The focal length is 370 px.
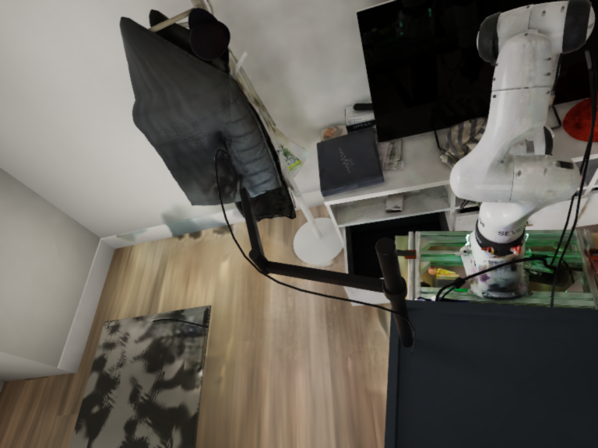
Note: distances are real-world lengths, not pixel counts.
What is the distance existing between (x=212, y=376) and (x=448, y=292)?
1.419 meters

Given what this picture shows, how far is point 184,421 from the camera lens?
1861mm

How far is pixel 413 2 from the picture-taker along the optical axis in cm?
117.6

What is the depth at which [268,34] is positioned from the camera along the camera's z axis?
1.474m

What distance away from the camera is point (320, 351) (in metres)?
1.859

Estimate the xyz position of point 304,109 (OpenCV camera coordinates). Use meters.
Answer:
(0.025, -0.559, 1.777)

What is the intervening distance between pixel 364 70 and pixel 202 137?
787mm

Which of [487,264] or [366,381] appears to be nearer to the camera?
[487,264]

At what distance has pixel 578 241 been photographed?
1.049m

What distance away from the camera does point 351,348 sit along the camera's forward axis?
5.980ft

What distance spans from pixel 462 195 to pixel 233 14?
3.674 ft

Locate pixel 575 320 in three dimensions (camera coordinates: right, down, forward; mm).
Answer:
(631, 221, 834)

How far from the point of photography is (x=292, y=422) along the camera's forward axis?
1717mm

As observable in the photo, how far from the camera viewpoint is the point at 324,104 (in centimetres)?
175.8

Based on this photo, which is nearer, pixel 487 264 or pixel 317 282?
pixel 487 264

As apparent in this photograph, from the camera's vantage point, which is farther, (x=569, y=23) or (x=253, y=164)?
(x=253, y=164)

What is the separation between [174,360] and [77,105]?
1.418m
